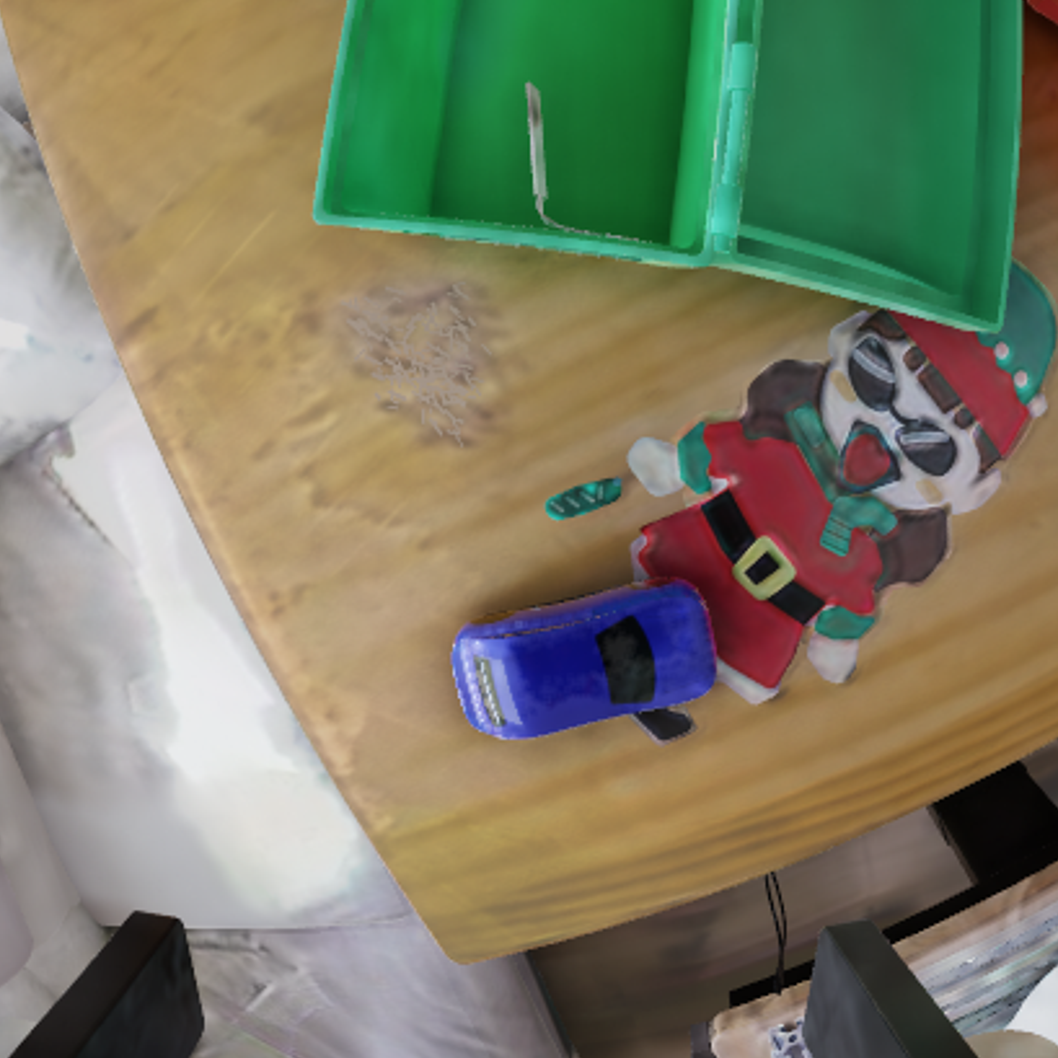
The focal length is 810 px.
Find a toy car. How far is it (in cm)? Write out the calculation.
Location: (536, 676)
Edges: (457, 688), (710, 631)
Size in pixels = sqrt((710 - 457)^2 + (688 - 631)^2) = 259 px
Actual size: about 6.7 cm
Depth = focal length * actual size / size in pixels = 810 * 6.7 / 259 = 21.0 cm
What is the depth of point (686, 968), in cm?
126.2
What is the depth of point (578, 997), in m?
1.302
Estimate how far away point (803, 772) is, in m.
0.215
